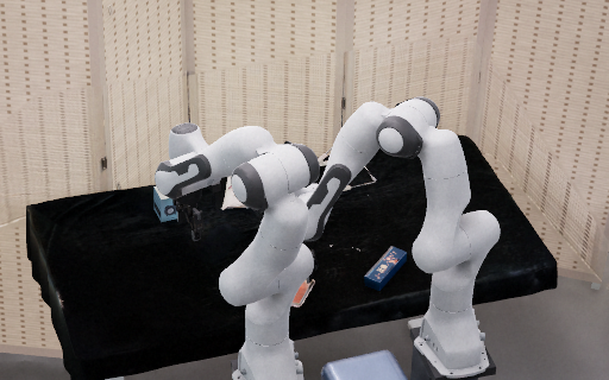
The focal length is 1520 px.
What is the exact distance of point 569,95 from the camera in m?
5.01

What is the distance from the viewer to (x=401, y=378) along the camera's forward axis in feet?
13.03

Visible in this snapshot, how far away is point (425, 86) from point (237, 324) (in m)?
1.25

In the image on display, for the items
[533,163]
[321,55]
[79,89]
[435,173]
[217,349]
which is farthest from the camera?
[533,163]

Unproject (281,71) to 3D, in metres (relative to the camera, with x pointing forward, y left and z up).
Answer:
(4.869, 0.074, 0.380)

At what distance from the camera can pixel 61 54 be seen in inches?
172.40

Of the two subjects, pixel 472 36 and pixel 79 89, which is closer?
pixel 79 89

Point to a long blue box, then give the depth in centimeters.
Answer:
[374, 282], 426.5 centimeters

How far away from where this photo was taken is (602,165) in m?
5.13

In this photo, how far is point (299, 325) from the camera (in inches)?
164.75

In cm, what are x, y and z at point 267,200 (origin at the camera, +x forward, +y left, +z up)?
(350.7, 8.7, -2.3)

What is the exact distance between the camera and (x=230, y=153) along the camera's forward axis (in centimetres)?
360.8

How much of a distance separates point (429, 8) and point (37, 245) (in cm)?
144.6

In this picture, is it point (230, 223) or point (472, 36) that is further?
point (472, 36)

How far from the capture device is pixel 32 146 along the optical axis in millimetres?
4582

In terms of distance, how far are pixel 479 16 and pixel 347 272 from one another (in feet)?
3.60

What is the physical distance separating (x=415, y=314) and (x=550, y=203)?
1175 mm

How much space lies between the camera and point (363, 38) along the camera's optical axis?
188.08 inches
